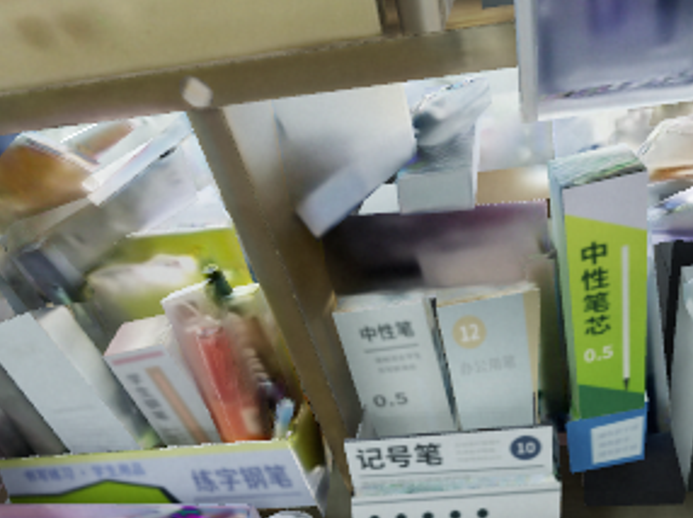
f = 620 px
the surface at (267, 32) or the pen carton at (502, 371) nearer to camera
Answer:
The surface at (267, 32) is closest.
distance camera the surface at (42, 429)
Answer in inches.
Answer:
21.6 in or so.
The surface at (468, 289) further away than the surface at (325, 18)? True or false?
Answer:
true
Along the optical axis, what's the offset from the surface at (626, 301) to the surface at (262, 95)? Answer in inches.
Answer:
Approximately -2.0 in.
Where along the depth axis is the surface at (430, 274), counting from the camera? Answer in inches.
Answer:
Maybe 15.4 in.
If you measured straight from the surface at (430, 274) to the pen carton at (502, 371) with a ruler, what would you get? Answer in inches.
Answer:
The distance is about 3.3 in.
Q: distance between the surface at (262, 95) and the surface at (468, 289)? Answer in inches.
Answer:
The distance is about 6.6 in.
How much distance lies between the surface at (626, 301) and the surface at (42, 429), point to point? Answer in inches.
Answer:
Approximately 18.6 in.
